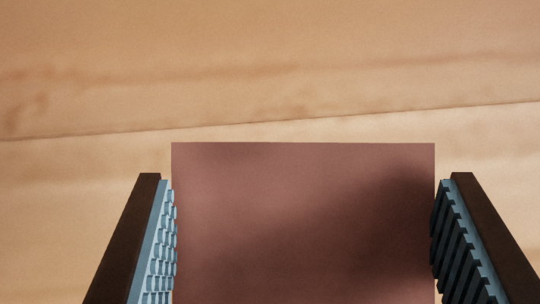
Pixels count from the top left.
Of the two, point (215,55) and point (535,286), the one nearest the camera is point (535,286).
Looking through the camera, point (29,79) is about 21.0 cm away.
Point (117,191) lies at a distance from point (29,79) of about 6.0 cm.
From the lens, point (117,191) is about 20.3 cm away.
